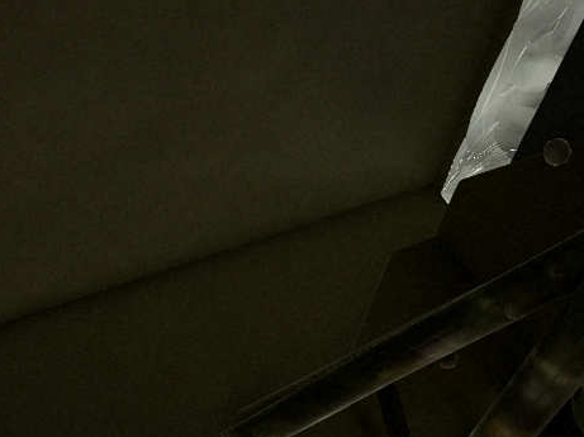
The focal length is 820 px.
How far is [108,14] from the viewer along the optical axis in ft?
0.85

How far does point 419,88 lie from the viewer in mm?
380

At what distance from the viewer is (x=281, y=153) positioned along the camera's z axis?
0.36 meters

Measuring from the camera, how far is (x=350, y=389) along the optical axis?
0.20m

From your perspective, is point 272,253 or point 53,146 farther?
point 272,253

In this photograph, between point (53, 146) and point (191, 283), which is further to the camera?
point (191, 283)

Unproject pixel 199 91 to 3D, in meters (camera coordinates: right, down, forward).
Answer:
(-0.034, -0.047, 0.305)

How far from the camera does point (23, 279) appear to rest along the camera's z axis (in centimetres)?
32.6

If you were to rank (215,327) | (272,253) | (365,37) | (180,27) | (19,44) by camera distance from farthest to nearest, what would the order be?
(272,253), (215,327), (365,37), (180,27), (19,44)

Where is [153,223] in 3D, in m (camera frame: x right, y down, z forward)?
(-0.058, 0.002, 0.345)

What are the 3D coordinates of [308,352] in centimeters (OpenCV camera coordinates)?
(0.7, 5.8, 35.6)

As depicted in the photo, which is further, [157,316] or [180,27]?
[157,316]

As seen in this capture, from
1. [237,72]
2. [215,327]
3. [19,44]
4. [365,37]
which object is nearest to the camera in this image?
[19,44]

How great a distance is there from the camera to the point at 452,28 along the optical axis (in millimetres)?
361

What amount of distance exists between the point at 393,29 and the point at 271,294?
0.424 ft

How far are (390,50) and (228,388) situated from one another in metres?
0.16

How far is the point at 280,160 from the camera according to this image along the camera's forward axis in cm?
36.2

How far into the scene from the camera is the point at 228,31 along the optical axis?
0.956ft

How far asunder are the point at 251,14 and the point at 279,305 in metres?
0.14

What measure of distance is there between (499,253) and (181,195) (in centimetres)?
13.7

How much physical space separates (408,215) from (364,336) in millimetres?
122

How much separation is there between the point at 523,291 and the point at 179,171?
19.3 cm

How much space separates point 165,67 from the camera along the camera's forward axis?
0.944 ft
